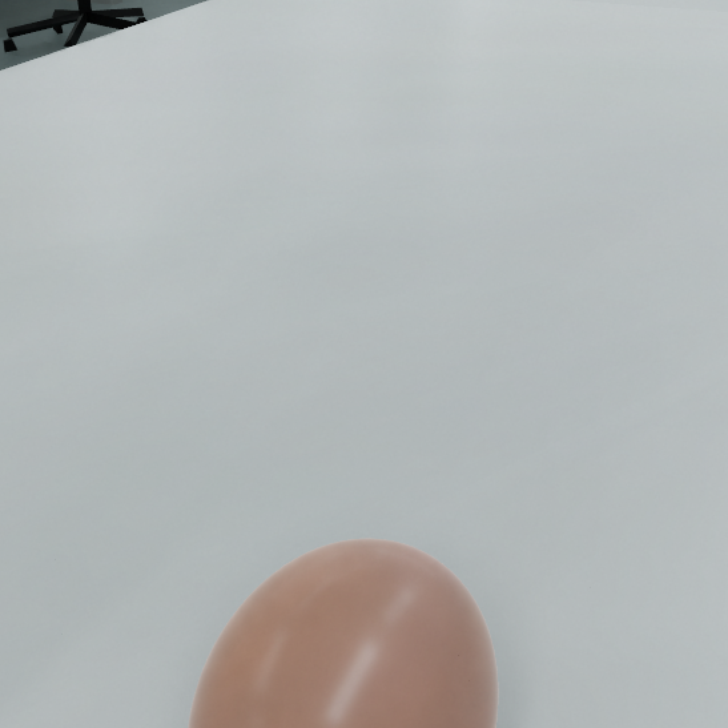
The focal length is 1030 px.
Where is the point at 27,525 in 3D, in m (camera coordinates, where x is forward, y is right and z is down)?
(0.224, -0.075, 0.036)

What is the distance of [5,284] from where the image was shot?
33.3 cm

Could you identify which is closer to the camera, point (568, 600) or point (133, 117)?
point (568, 600)

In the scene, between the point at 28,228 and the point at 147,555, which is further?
the point at 28,228

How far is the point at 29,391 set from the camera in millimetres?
274

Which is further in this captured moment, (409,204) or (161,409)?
(409,204)

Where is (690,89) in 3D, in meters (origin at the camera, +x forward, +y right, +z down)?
(0.528, 0.160, -0.135)

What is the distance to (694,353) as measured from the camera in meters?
0.29

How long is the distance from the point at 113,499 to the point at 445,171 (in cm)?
24.1

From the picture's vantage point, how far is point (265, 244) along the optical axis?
0.36 m

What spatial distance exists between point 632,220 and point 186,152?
0.628 feet

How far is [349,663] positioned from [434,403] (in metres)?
0.14

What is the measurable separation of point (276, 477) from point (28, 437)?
0.07m

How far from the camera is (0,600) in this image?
0.20 m

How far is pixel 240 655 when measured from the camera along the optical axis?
5.45 inches

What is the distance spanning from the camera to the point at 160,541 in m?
0.22

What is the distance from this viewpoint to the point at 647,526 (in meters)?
0.23
